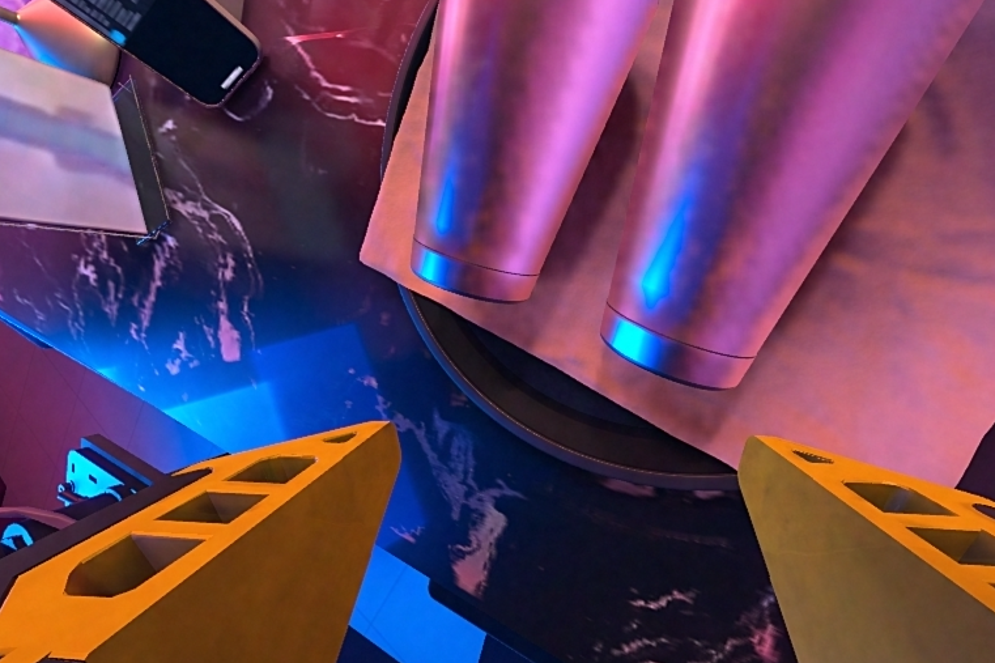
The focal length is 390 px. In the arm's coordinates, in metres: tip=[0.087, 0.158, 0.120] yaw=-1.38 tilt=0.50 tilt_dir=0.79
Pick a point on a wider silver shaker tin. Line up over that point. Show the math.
Wider silver shaker tin: at (800, 12)
Where the gripper would land: (625, 368)
Error right in the picture ≈ 0.051 m
Error up in the picture ≈ 0.110 m
Picture right, in the arm's axes = (cos(yaw), sin(yaw)) = (cos(-1.38), sin(-1.38)) = (0.190, -0.982)
Picture up, in the arm's axes = (-sin(yaw), cos(yaw)) = (0.982, 0.190)
Move = error right × picture right + error up × picture up = 0.051 × (0.190, -0.982) + 0.110 × (0.982, 0.190) = (0.118, -0.029) m
Goal = tip + move = (0.087, 0.158) + (0.118, -0.029) = (0.205, 0.129) m
Length of the move = √(0.118² + (-0.029)²) = 0.122 m
Lined up to begin with (within 0.02 m)? 0.122 ≥ 0.02, so no
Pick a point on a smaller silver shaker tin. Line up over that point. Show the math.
Smaller silver shaker tin: at (548, 26)
Where the gripper would land: (625, 368)
Error right in the picture ≈ -0.019 m
Error up in the picture ≈ 0.128 m
Picture right, in the arm's axes = (cos(yaw), sin(yaw)) = (cos(-1.38), sin(-1.38)) = (0.190, -0.982)
Picture up, in the arm's axes = (-sin(yaw), cos(yaw)) = (0.982, 0.190)
Move = error right × picture right + error up × picture up = -0.019 × (0.190, -0.982) + 0.128 × (0.982, 0.190) = (0.122, 0.043) m
Goal = tip + move = (0.087, 0.158) + (0.122, 0.043) = (0.209, 0.201) m
Length of the move = √(0.122² + 0.043²) = 0.129 m
Lined up to begin with (within 0.02 m)? 0.129 ≥ 0.02, so no
